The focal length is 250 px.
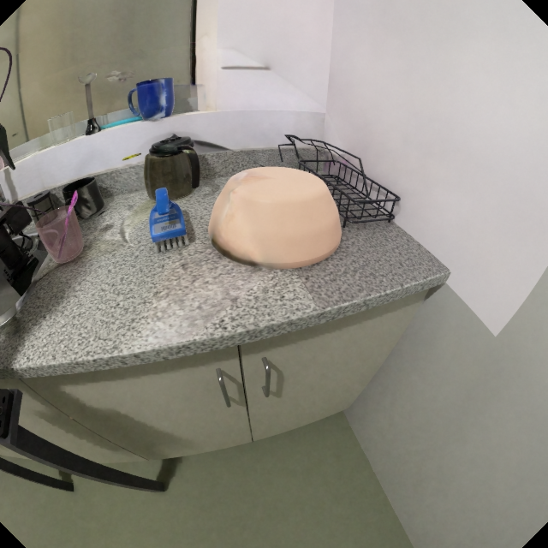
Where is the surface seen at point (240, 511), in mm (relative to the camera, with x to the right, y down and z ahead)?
(-128, 903, 663)

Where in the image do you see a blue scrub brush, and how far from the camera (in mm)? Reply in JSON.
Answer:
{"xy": [174, 225], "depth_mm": 438}

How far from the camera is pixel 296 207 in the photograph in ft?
1.261

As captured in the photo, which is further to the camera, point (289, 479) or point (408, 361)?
point (289, 479)

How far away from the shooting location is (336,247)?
0.461 m

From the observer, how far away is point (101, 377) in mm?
319

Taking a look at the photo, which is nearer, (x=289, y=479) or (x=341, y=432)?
(x=289, y=479)

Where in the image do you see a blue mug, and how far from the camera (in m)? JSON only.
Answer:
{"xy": [156, 98], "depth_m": 0.523}

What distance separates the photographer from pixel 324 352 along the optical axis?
1.578ft

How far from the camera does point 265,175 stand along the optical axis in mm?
456

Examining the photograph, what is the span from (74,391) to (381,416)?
88.0 centimetres

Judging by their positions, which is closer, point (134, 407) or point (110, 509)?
point (134, 407)

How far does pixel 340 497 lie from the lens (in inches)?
27.84

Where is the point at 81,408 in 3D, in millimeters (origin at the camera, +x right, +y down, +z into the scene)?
(-390, 274, 361)

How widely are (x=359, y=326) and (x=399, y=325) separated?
15.5 cm

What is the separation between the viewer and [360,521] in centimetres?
61.8

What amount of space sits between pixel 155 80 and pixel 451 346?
976 millimetres

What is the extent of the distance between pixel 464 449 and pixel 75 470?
87.3cm

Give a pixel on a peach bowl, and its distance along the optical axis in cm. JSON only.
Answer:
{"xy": [256, 217], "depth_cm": 38.4}

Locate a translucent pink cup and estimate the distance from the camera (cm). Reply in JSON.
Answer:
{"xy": [54, 236], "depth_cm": 35.2}

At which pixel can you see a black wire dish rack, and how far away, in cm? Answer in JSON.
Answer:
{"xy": [361, 167], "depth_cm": 48.9}

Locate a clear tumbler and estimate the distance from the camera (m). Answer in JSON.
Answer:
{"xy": [65, 128], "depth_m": 0.479}

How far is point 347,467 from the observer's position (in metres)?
0.811
